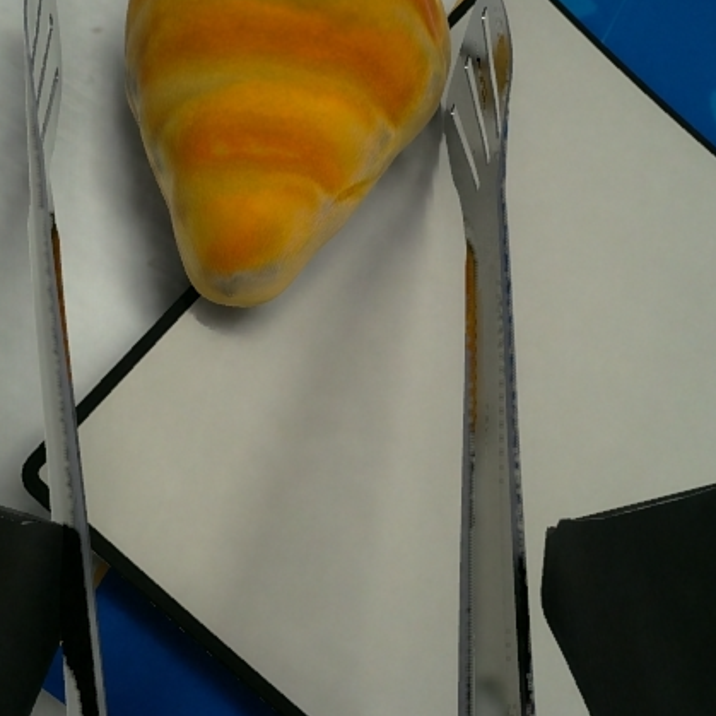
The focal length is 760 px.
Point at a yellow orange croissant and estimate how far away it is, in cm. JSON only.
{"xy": [269, 163], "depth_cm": 16.1}
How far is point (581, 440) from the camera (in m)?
0.214
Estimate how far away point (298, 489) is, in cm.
17.8
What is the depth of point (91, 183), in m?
0.204
